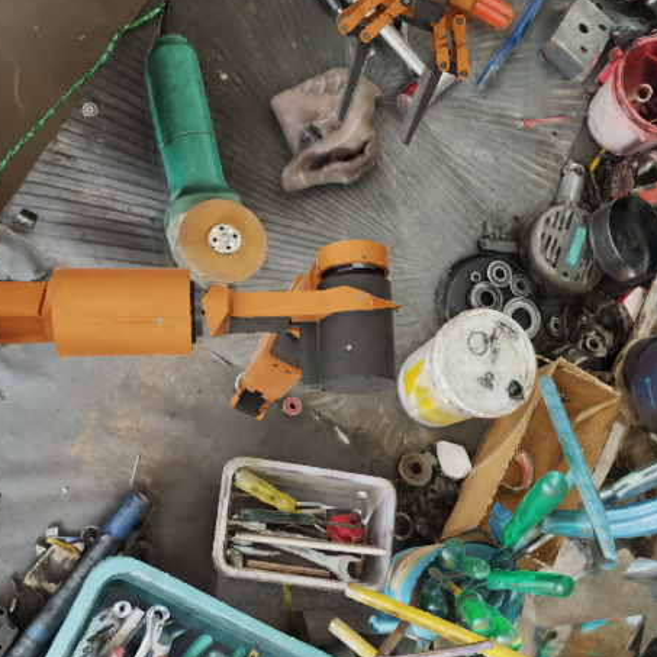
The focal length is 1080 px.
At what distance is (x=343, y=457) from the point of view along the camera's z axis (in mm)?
1113

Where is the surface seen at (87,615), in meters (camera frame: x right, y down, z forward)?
(-0.225, 0.268, 0.989)

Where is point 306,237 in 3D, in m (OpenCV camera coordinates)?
(-0.023, -0.094, 1.179)

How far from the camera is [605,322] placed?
4.088ft

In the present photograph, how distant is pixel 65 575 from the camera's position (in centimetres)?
99.4

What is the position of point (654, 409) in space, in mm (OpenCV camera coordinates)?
(327, 82, 1079)

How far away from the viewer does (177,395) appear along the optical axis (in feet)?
3.559

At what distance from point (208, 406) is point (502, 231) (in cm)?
40.2

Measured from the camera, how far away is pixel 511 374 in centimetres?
107.9

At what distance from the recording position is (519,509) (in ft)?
3.024

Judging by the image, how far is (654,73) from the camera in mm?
1313

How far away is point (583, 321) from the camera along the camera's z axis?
1.225 m

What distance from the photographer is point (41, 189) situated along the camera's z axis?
1112 mm
